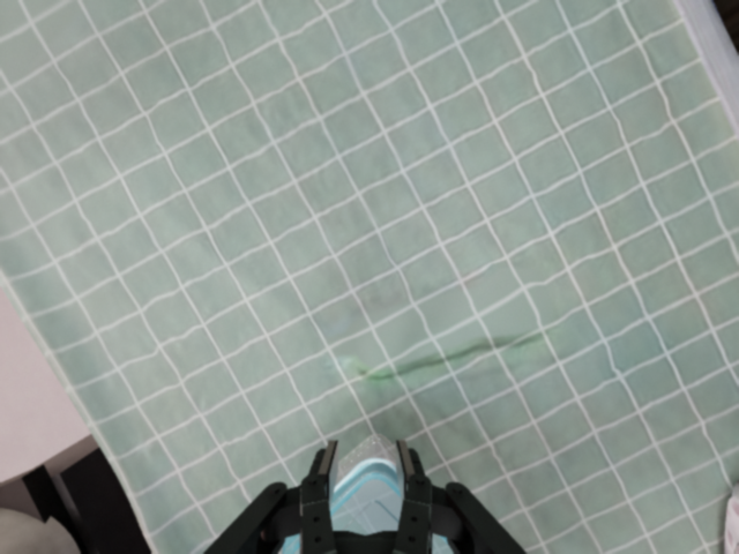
which way to nudge the arm for pixel (594, 227), left or right

Right

Pixel (594, 227) — how far ahead of the fingertips along the approach axis in metres? A rough figure will do.

0.04 m

Which direction along each gripper axis, and how far, to get the fingertips on pixel (88, 49) in metres? A rough figure will do.

Left by 0.26 m, up by 0.34 m, forward by 0.01 m

Which way is pixel (98, 488), left or right of the gripper jaws?

Left

tell me up or down in the wrist image to point at pixel (98, 488)

Down

